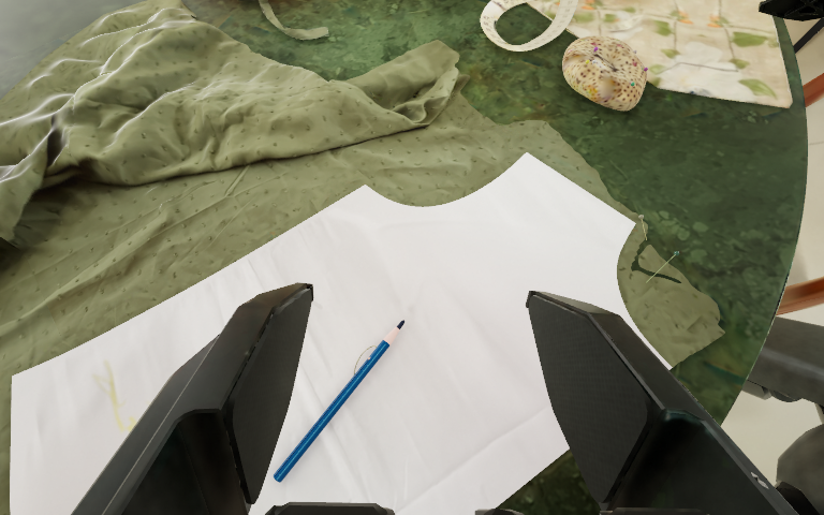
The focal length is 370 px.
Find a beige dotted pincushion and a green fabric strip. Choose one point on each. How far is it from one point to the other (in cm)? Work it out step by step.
Beige dotted pincushion: pixel (621, 87), depth ≈ 35.2 cm
Green fabric strip: pixel (271, 16), depth ≈ 42.8 cm
Offset in the image plane ≈ 38.5 cm
Depth offset = 42.8 - 35.2 = 7.6 cm
Distance = √(offset in the image plane² + depth offset²) = √(38.5² + 7.6²) = 39.2 cm
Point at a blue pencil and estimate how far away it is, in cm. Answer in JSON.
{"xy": [315, 428], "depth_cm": 24.4}
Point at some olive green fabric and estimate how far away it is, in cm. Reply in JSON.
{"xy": [162, 148], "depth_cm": 33.5}
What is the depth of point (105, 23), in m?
0.421
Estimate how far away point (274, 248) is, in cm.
30.6
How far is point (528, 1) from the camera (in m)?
0.443
